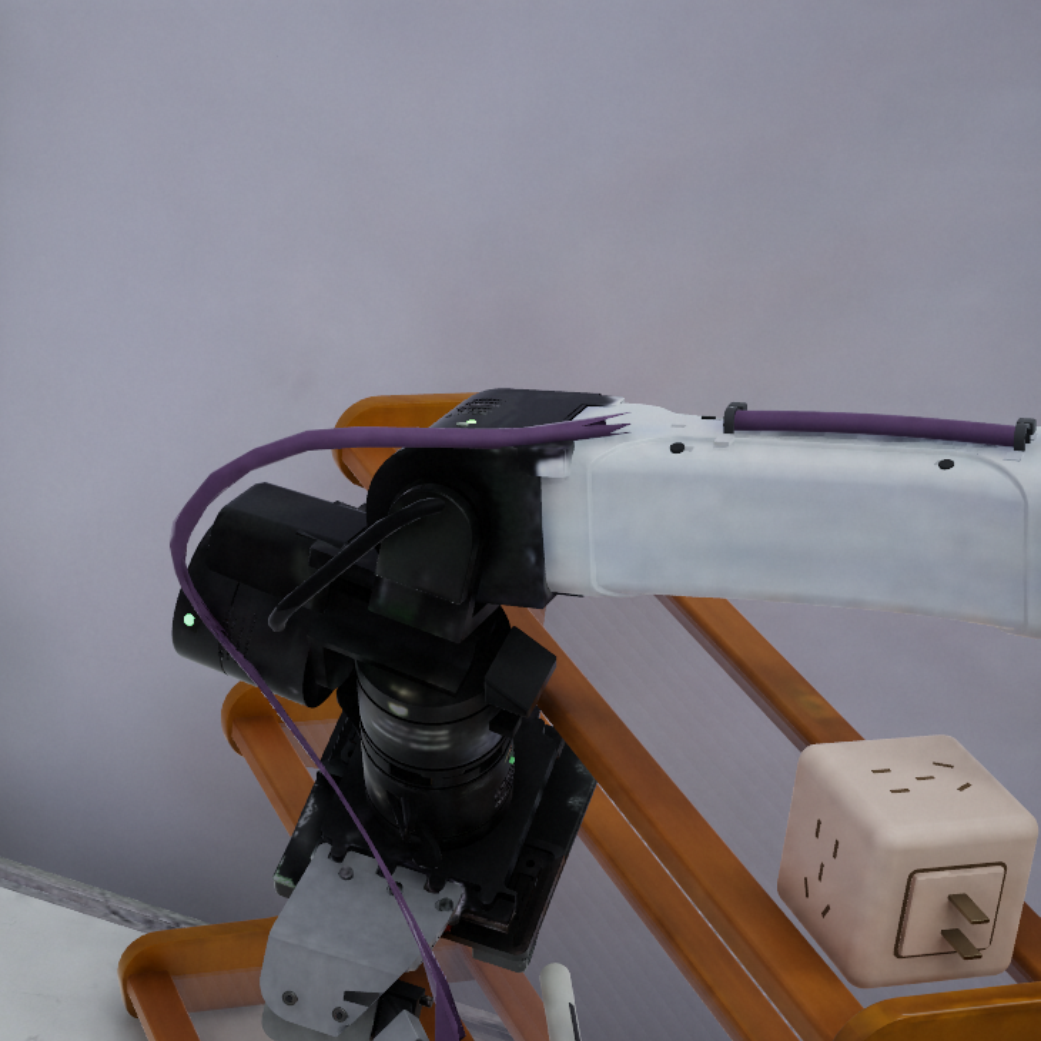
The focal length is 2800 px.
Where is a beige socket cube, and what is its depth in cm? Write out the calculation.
Pixel: (863, 826)
Endpoints: (778, 871), (1033, 851)
Apparent size = √((1033 − 778)² + (871 − 851)²) = 256 px
Real size ≈ 8.4 cm
Depth = focal length × real size / apparent size = 2800 × 8.4 / 256 = 91.9 cm
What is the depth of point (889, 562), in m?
0.900
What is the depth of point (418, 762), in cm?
101.2
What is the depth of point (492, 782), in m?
1.038
